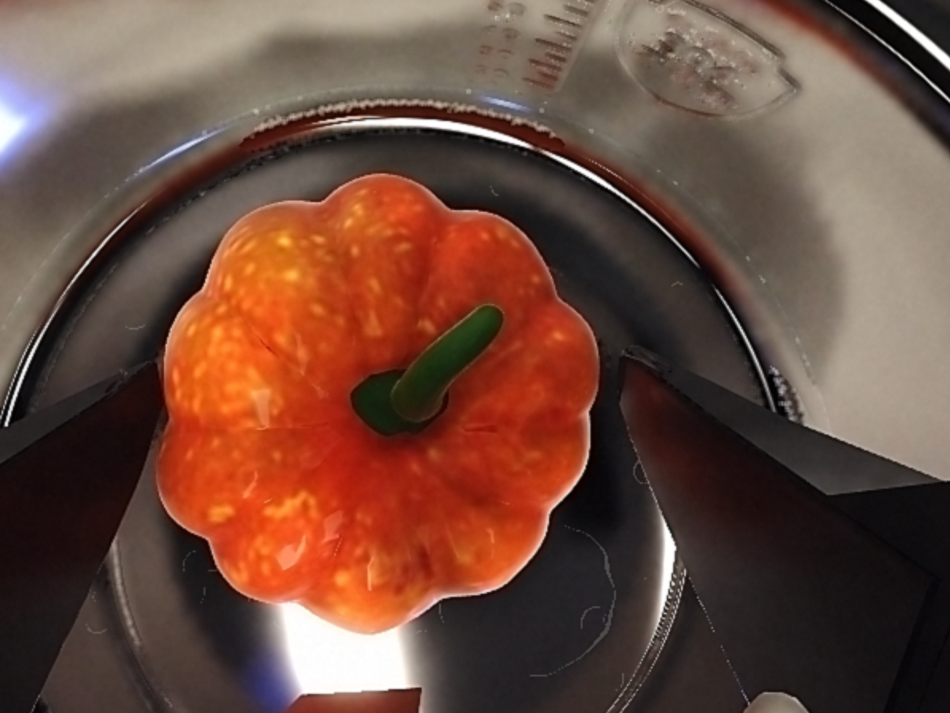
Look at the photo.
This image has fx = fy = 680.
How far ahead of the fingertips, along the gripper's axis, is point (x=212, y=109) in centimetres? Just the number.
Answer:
3.7
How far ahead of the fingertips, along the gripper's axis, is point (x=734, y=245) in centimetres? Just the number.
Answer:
2.9
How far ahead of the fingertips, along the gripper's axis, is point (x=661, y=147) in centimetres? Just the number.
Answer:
2.9
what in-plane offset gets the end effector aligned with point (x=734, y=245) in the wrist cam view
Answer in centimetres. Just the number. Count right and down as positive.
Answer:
(+7.6, -1.7)
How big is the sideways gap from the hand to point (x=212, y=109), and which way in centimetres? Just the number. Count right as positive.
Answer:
-3.8
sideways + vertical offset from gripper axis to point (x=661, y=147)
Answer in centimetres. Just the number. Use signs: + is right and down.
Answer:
(+5.7, -3.9)
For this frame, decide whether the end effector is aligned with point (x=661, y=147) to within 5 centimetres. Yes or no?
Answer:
No
